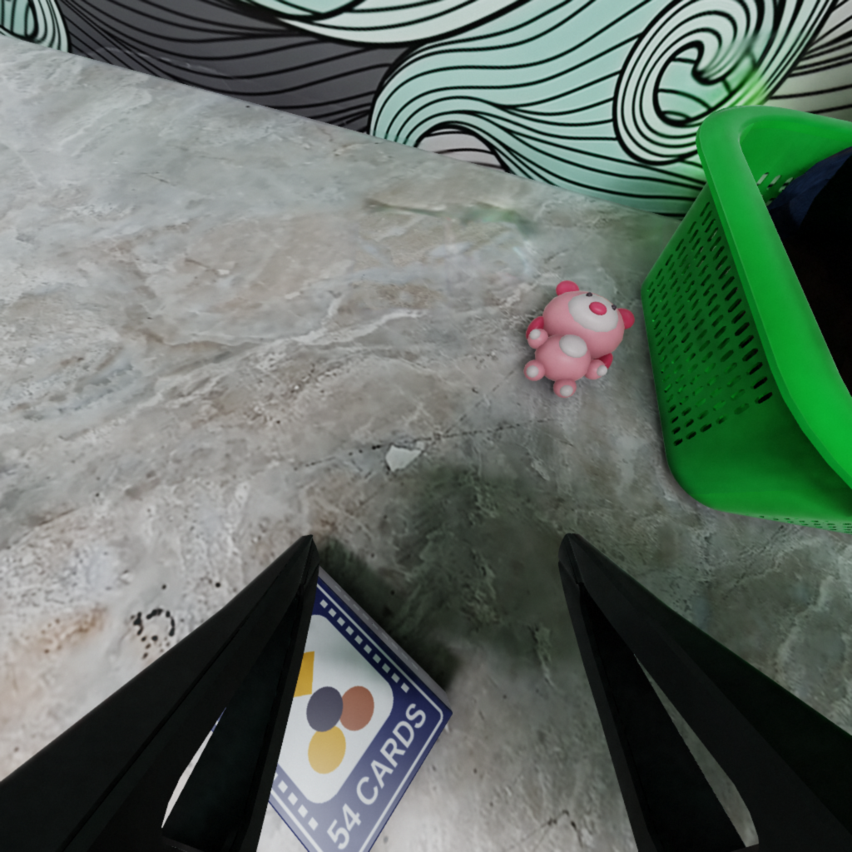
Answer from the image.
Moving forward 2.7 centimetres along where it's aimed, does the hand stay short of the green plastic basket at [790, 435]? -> yes
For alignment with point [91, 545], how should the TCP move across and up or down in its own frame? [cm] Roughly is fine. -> left by 17 centimetres and down by 4 centimetres
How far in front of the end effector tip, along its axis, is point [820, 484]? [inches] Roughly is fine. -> 1 inch
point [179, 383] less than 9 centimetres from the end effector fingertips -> no
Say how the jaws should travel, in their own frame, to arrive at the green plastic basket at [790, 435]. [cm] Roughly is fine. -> right by 14 centimetres, up by 2 centimetres and forward by 4 centimetres
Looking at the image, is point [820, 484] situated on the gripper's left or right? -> right
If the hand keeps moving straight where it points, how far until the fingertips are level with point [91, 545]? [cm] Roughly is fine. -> 3 centimetres
